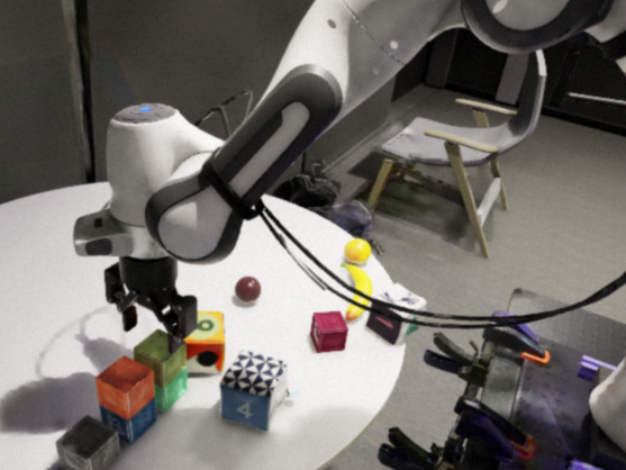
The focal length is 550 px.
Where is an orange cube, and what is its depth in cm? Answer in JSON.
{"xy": [129, 394], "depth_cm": 74.7}
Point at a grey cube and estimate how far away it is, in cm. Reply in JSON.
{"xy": [89, 446], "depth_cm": 72.1}
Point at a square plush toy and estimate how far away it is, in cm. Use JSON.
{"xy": [244, 385], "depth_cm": 81.0}
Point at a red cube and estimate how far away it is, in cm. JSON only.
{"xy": [332, 334], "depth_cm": 99.3}
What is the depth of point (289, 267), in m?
1.225
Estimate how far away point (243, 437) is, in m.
0.829
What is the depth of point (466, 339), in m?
2.297
